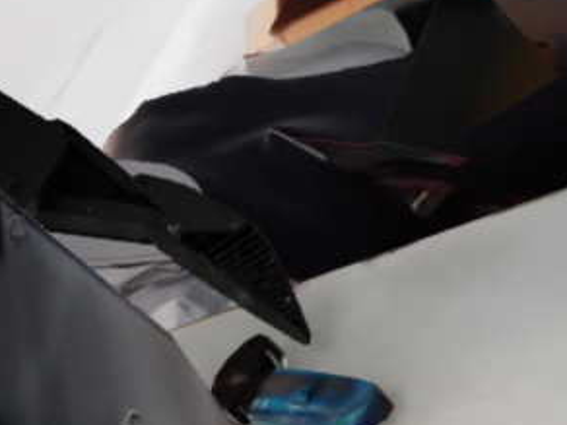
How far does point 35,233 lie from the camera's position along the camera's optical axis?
1.172 feet

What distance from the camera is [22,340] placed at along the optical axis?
347mm

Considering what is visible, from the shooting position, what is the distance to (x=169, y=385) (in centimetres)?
37.2

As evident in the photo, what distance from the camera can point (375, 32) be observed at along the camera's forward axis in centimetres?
155.4

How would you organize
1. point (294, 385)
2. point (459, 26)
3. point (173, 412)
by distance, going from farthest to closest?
1. point (459, 26)
2. point (294, 385)
3. point (173, 412)

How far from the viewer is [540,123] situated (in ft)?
4.696

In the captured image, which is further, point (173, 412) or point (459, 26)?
point (459, 26)

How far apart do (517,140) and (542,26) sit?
0.792 feet

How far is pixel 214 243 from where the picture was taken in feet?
2.078

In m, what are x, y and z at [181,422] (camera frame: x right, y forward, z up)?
(-0.025, 0.371, -0.051)

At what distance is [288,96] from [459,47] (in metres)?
0.168

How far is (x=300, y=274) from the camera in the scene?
1.197 m

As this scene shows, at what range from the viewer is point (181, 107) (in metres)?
1.426

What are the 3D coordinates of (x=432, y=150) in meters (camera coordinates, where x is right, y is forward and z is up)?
(0.133, 1.340, 0.056)

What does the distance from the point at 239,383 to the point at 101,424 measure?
11.23 inches

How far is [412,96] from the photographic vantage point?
4.425 ft

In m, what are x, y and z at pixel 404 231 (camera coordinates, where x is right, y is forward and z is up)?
(0.101, 1.245, -0.016)

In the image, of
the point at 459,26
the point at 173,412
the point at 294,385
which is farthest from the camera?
the point at 459,26

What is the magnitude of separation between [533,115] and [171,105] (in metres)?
0.346

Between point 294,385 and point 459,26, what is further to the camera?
point 459,26

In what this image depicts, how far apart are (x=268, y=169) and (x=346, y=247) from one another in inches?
4.29

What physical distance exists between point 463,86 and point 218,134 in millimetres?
234
